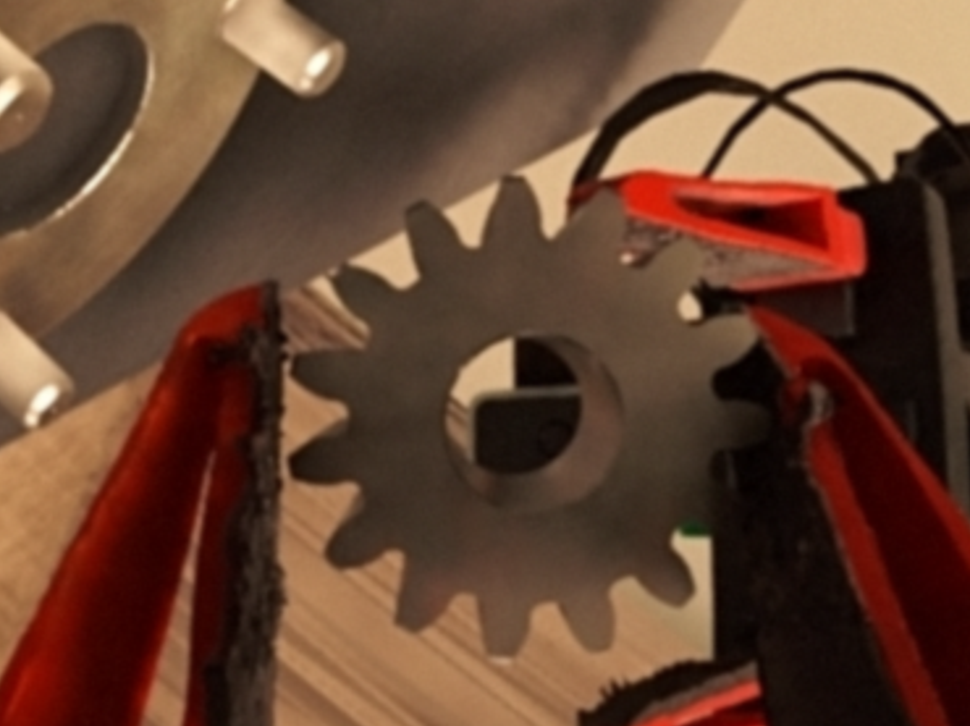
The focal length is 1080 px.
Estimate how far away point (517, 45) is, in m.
0.47
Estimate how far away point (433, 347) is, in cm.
9.1
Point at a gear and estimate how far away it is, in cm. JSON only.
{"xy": [415, 507], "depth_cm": 8.9}
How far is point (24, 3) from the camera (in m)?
0.17
